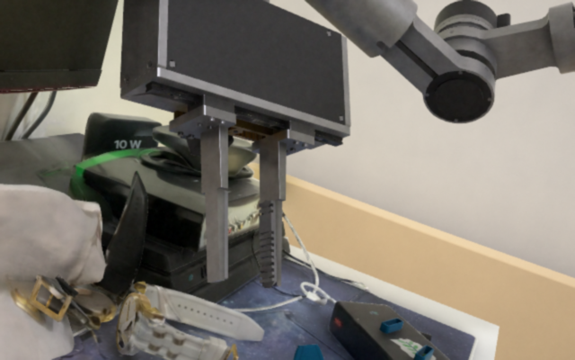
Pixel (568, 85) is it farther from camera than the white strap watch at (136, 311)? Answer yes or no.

yes

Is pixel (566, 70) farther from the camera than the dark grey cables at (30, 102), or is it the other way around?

The more distant is the dark grey cables at (30, 102).

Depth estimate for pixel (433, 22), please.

Approximately 1.345 metres.

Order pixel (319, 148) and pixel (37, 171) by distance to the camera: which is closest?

The nearer one is pixel (37, 171).

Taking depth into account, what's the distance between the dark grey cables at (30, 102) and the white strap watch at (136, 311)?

My estimate is 0.401 metres.

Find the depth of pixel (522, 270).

It's 1.289 metres away.

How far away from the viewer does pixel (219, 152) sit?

Its depth is about 0.446 metres.

